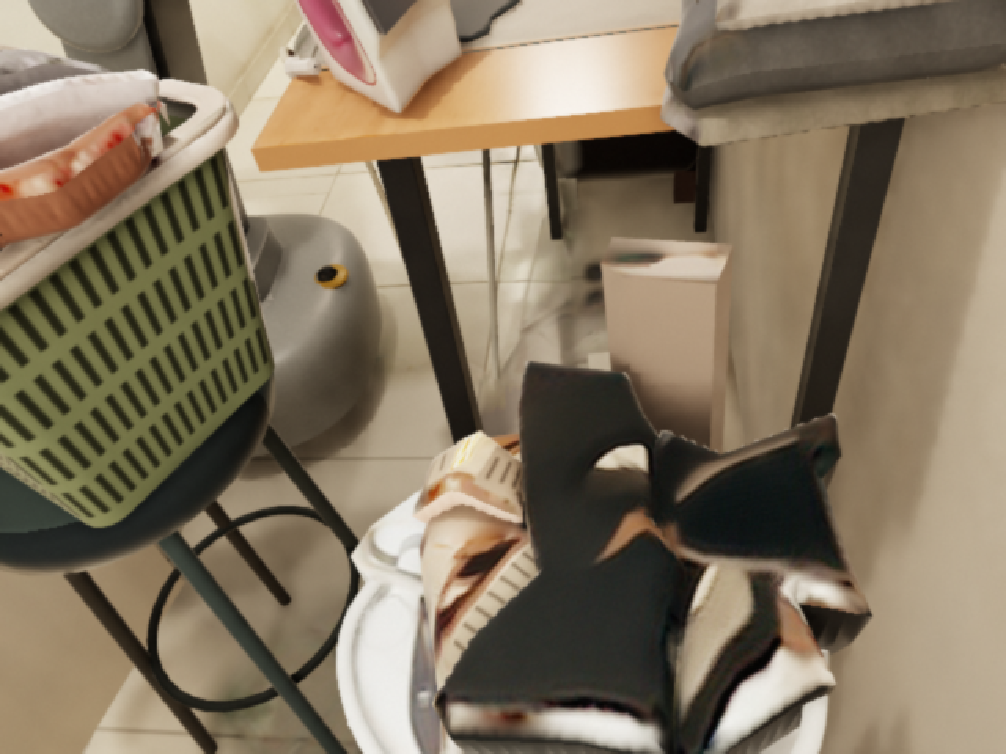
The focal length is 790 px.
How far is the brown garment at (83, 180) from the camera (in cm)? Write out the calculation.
True size ≈ 4.1 cm
Edges: (67, 146), (99, 211)
Size in pixels = √((99 − 67)² + (211 − 146)²) = 72 px
Depth = focal length × true size / size in pixels = 790 × 4.1 / 72 = 45.0 cm
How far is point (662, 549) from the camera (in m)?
0.425
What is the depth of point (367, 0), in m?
0.480
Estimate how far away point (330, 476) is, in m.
1.521
